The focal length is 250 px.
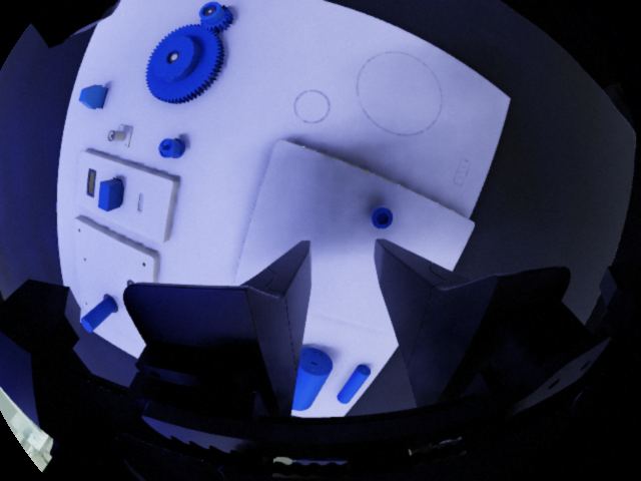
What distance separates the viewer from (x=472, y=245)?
0.607ft

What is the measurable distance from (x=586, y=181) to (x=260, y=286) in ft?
1.134

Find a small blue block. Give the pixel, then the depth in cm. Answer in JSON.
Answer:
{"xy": [91, 99], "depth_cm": 11.7}

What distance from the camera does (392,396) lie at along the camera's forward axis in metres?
0.243

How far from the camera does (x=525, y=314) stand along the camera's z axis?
3.8 cm

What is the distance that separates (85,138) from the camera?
0.466 feet

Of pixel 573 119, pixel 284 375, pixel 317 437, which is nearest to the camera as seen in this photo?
pixel 317 437

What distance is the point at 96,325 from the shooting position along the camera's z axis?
0.154 metres

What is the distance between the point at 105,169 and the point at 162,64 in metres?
0.097

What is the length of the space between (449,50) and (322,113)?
11.7cm

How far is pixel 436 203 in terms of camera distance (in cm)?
15.4

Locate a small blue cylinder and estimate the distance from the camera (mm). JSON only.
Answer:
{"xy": [382, 213], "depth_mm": 146}

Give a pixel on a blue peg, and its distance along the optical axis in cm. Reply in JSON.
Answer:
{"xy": [94, 318], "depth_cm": 15.3}

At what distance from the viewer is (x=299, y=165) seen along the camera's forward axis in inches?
5.73

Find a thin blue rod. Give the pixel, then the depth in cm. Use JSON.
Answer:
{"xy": [346, 396], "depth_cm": 21.3}

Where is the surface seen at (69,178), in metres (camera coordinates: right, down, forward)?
(-0.248, -0.061, 0.152)

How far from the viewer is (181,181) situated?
160 millimetres

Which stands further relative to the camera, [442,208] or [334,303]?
[334,303]

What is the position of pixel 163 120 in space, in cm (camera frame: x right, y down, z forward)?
(-11.6, -8.8, 14.5)

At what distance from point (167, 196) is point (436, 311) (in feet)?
0.579
